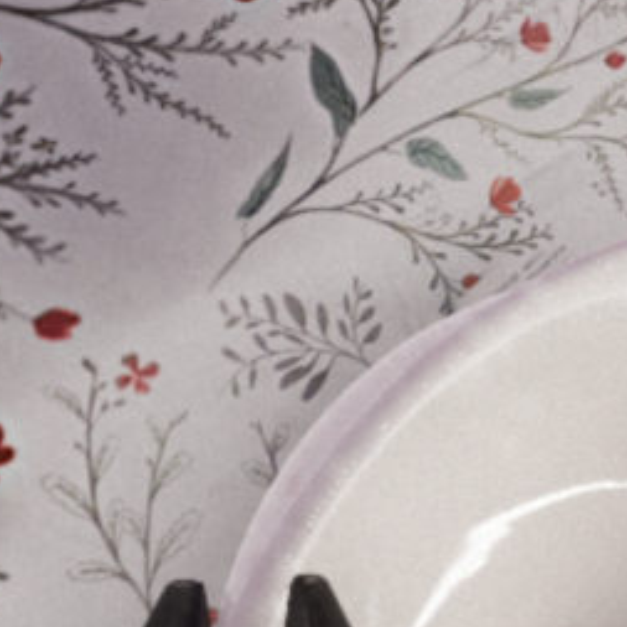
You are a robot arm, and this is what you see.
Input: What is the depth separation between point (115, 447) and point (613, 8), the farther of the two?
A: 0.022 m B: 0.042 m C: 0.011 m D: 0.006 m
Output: B: 0.042 m
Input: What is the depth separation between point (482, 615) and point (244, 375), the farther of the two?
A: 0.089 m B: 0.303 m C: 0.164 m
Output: A: 0.089 m
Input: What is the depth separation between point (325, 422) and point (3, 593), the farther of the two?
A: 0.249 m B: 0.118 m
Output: B: 0.118 m
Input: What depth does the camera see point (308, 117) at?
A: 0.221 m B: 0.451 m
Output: A: 0.221 m
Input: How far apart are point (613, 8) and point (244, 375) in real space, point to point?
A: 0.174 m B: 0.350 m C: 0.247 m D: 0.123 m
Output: A: 0.174 m
